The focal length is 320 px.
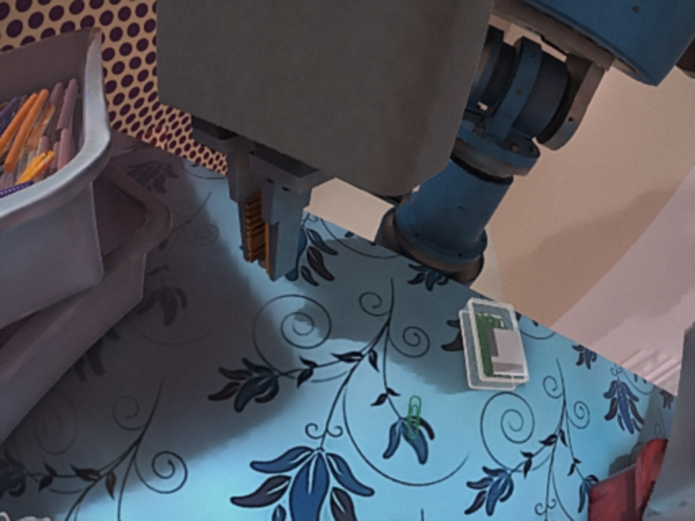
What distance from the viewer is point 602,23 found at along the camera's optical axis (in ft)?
0.464

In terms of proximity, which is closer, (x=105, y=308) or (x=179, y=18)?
(x=179, y=18)

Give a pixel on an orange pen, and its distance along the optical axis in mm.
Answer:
(11,159), 105 mm

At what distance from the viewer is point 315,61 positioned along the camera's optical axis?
0.069m

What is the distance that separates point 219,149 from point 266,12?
0.062 metres

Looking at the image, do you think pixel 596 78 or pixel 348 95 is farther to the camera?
pixel 596 78

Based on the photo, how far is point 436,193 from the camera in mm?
355

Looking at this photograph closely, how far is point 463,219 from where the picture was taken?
0.353 metres

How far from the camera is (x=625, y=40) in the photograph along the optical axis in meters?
0.140

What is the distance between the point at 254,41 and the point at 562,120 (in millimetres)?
295

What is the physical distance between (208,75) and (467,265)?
0.370 m

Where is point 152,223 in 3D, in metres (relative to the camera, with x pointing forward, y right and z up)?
(0.148, -0.103, 0.020)

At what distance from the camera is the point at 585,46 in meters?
0.179

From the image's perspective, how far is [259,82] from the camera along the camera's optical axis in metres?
0.082

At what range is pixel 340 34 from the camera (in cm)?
6.1

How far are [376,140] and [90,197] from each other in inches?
4.04

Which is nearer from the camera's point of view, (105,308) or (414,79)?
(414,79)

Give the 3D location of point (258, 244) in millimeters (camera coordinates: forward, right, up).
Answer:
(163, -46, 8)
